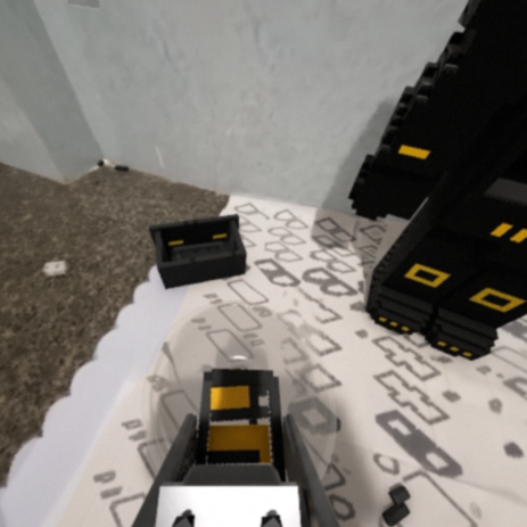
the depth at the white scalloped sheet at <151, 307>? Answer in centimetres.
28.5 cm
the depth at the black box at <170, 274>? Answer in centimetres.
28.3 cm
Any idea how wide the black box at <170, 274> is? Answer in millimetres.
108 mm
